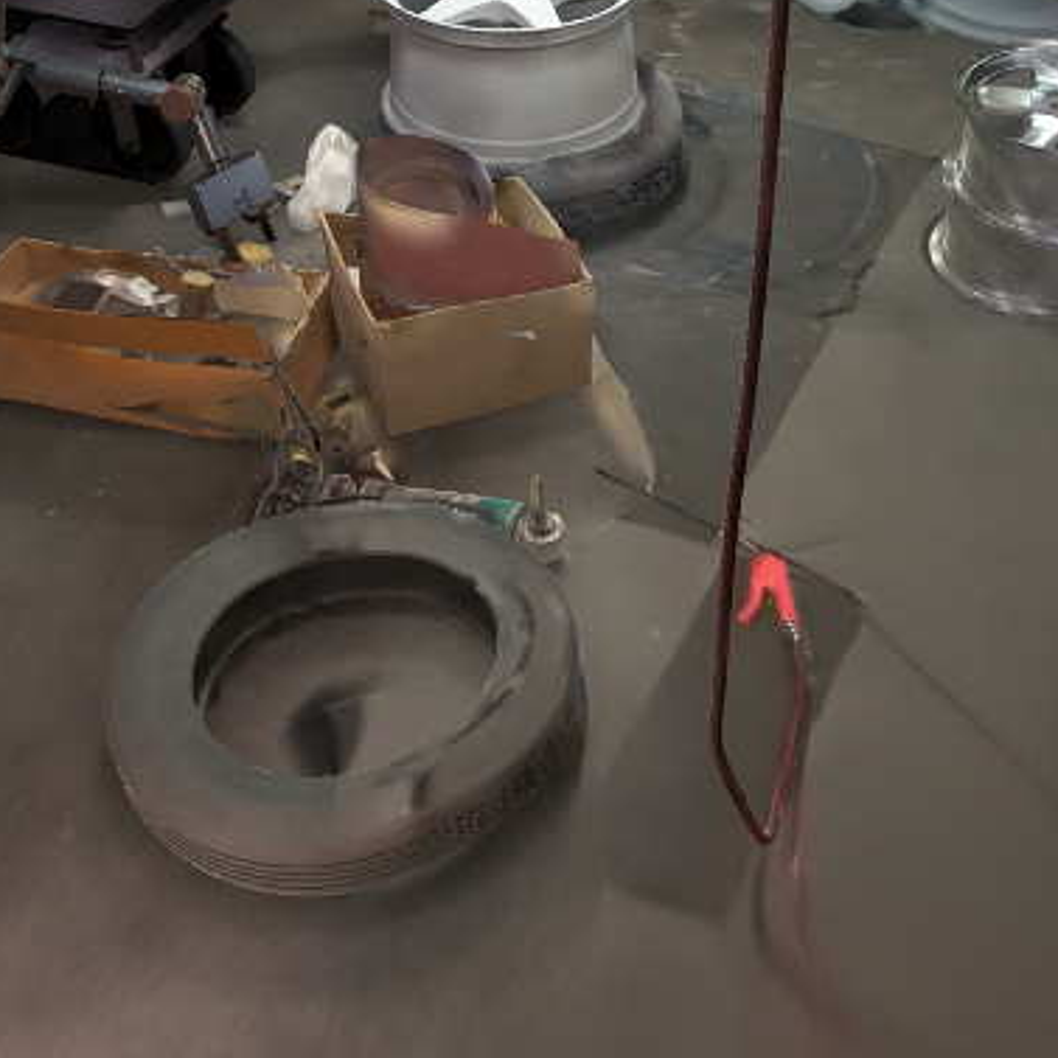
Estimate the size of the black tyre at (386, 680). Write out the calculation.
Real size ~ 58.3 cm
Edges: (118, 770), (575, 618)
Size in pixels = sqrt((575 - 118)**2 + (770 - 618)**2) = 482 px
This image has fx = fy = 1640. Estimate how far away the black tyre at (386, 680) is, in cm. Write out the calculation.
Distance from the camera = focal length * real size / size in pixels = 1640 * 58.3 / 482 = 198.4 cm
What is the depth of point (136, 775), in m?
1.937
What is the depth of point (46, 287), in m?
2.662
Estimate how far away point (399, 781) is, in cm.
192.2
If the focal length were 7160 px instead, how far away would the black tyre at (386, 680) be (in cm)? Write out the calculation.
Distance from the camera = focal length * real size / size in pixels = 7160 * 58.3 / 482 = 866.0 cm
